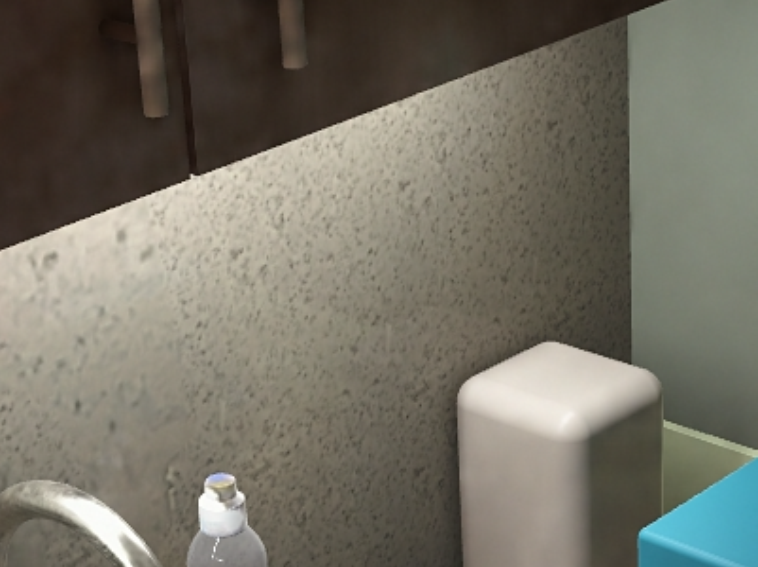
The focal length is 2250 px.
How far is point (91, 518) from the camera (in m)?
1.309
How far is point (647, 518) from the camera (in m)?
1.793
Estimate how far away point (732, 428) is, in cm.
189.2
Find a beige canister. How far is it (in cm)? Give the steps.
Location: (543, 550)
Edge pixels: (461, 497), (663, 497)
Apparent span = 663 - 461 = 202 px
Real span ≈ 16.0 cm
Distance = focal length * real span / apparent span = 2250 * 16.0 / 202 = 178.2 cm
